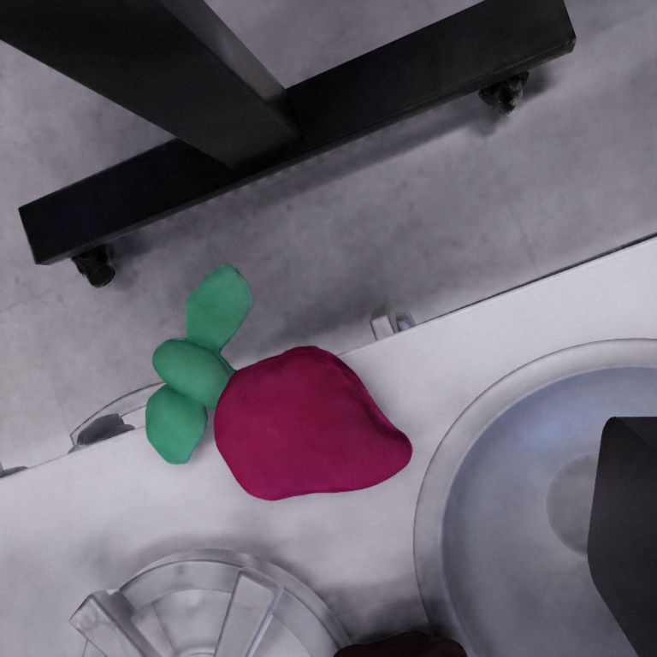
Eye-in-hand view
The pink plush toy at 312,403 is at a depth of 22 centimeters.
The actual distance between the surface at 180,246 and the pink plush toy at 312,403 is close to 56 centimeters.
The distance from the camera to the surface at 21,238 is 80 centimeters.
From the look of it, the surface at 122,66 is 39 centimeters from the camera.
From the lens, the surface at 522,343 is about 24 centimeters away.
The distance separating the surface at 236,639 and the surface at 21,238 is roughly 70 centimeters.
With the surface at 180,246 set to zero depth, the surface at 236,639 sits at -50 centimeters.
